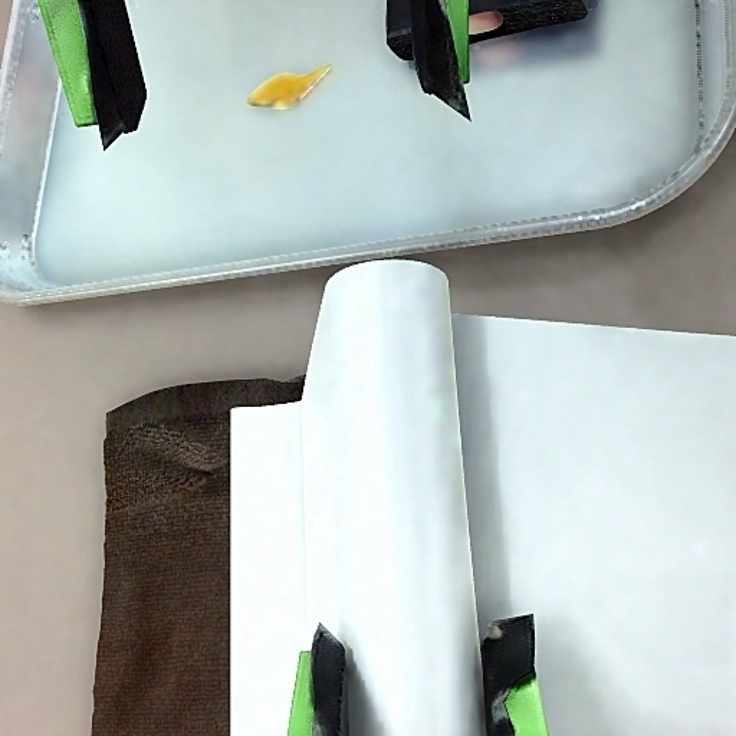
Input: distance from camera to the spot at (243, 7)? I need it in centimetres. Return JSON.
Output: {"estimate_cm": 42.1}
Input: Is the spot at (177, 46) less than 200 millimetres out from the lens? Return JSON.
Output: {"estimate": false}
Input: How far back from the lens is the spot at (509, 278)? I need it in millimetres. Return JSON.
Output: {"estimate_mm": 323}
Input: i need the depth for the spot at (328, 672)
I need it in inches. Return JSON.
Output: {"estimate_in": 5.6}
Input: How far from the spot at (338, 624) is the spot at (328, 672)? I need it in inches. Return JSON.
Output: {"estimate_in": 0.6}
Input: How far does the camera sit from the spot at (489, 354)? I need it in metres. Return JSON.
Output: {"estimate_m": 0.190}
